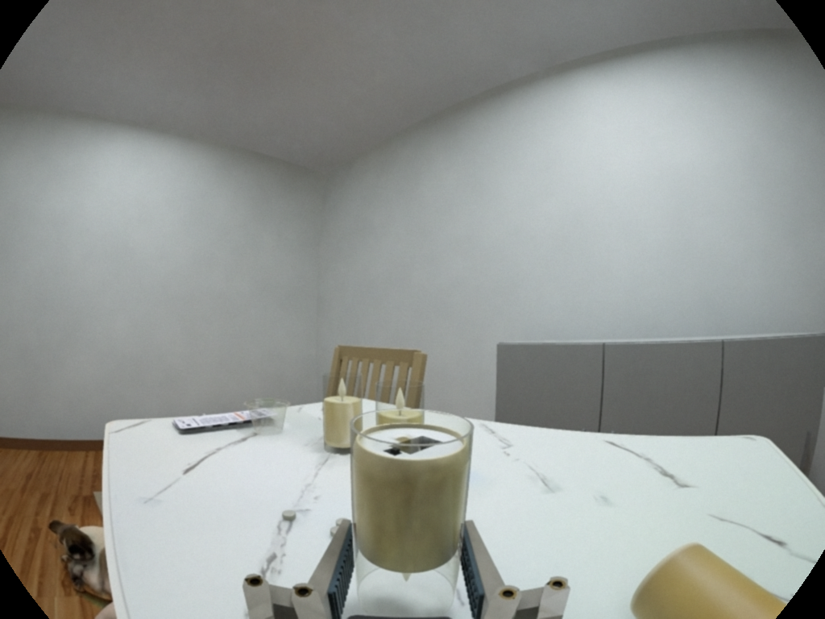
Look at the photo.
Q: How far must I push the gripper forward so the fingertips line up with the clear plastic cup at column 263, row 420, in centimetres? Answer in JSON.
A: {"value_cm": 28.1}
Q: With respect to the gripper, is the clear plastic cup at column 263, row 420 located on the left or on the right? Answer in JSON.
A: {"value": "left"}
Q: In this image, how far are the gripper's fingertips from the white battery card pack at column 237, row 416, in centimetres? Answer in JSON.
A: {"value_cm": 42.9}
